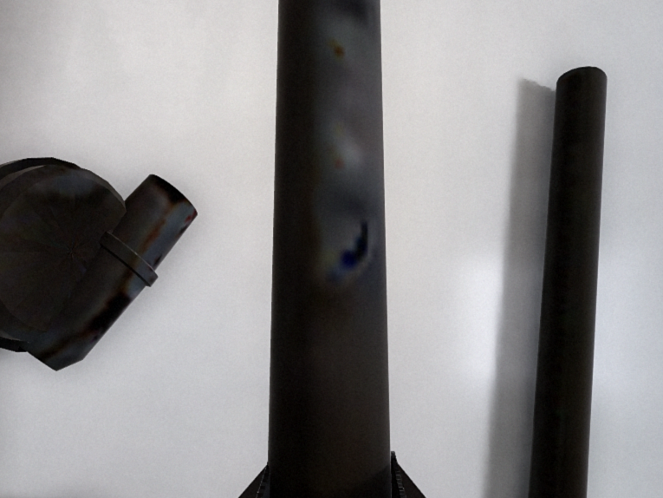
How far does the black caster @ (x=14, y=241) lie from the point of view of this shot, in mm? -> Depth: 110 millimeters.
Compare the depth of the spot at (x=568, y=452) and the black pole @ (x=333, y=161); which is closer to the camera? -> The black pole @ (x=333, y=161) is in front.
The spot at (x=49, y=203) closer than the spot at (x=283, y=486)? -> no
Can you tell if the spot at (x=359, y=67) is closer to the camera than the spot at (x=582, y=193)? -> yes
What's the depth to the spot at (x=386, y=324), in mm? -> Close to 89 millimeters.
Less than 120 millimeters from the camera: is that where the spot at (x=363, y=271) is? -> yes
